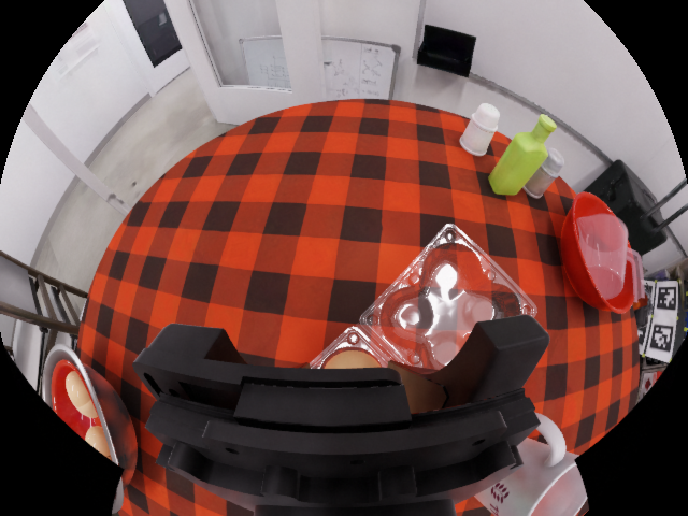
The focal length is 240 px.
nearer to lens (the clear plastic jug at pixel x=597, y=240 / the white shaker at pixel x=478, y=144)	clear plastic jug
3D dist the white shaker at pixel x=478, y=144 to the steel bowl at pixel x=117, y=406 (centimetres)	53
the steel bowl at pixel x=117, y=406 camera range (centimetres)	14
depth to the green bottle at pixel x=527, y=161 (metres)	0.20
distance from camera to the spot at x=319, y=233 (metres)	0.24
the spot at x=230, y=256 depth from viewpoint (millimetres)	235
